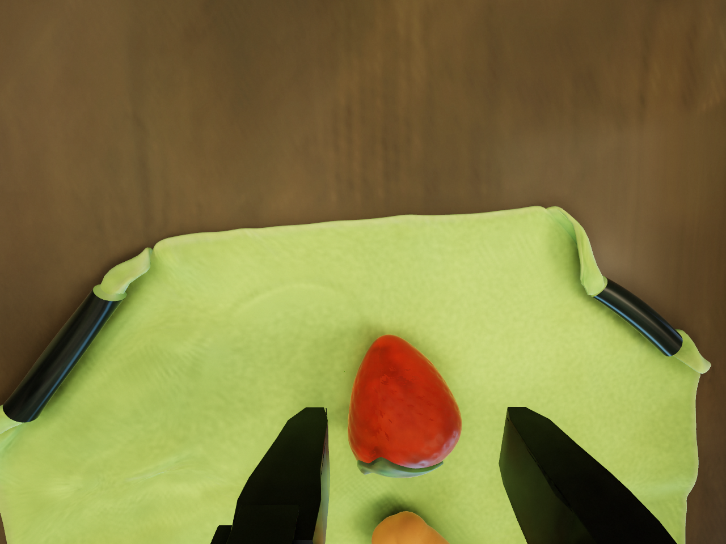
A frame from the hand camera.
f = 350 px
[request] up or down in the cam view to aim at the spot at pixel (82,20)
[reply] Up.
[request] up or down in the cam view to aim at the spot at pixel (144,46)
[reply] Up.
[request] lateral delta fingertips to the spot at pixel (144,46)
[reply] Left: 8.7 centimetres.
[request] Find the gripper displacement, left-right and up-down in the camera view, that aligns it with the spot at pixel (392,76).
[reply] Left: 0.5 centimetres, up: 11.8 centimetres.
